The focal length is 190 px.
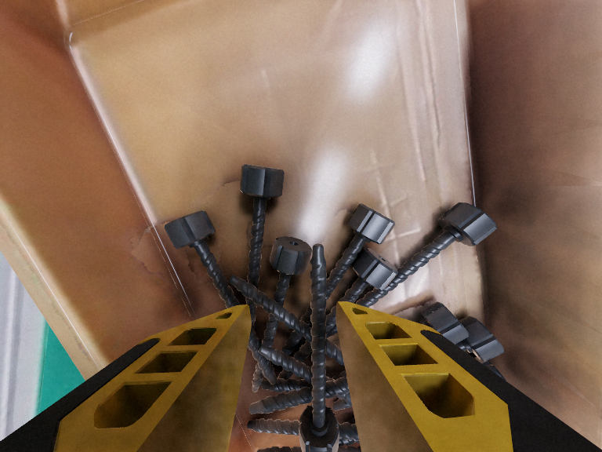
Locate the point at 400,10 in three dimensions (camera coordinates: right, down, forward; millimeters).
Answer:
(58, -124, 109)

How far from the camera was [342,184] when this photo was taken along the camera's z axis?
0.13 m

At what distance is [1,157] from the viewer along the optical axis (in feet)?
0.25

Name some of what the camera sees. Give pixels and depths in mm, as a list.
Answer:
- black rod [462,224]: 114 mm

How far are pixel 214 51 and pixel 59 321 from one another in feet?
0.52

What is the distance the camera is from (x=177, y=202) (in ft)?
0.43

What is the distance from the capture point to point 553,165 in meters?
0.09

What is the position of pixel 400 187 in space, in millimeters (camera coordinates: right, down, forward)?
(68, -26, 131)

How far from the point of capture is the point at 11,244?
0.08 metres

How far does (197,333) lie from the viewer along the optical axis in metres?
0.07

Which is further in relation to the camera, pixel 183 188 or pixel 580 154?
pixel 183 188

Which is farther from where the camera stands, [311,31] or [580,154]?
[311,31]

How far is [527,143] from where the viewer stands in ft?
0.32

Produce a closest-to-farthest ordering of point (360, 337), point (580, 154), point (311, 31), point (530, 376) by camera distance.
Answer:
1. point (360, 337)
2. point (580, 154)
3. point (311, 31)
4. point (530, 376)

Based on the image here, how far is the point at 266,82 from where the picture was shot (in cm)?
11.7

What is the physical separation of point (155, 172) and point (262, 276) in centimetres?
10.3

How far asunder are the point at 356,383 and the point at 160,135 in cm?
16.8

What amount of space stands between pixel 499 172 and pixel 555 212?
33 mm
